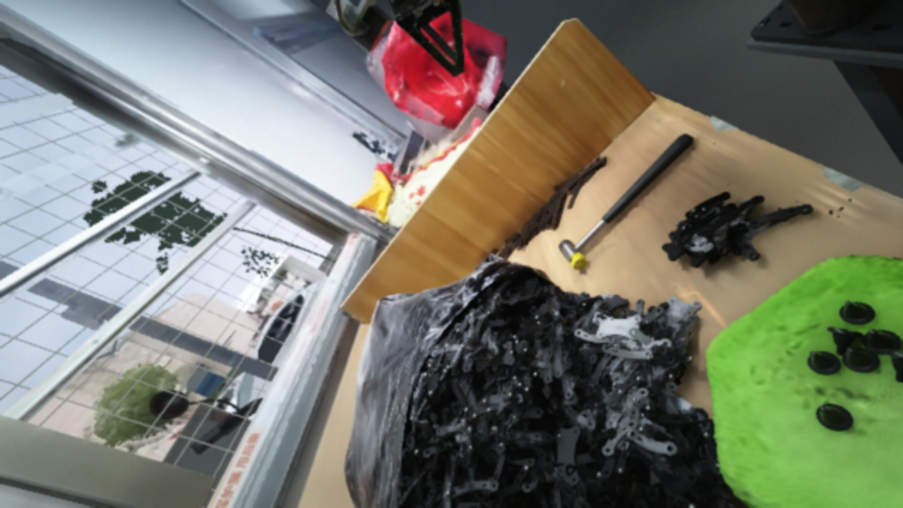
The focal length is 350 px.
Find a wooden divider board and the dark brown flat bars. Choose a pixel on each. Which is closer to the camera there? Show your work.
Wooden divider board: at (474, 222), depth ≈ 74.1 cm
Dark brown flat bars: at (593, 165), depth ≈ 62.3 cm
Depths: 62.3 < 74.1
Closer: dark brown flat bars
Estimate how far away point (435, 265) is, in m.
0.814
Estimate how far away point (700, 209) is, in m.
0.374
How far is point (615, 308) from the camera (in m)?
0.419
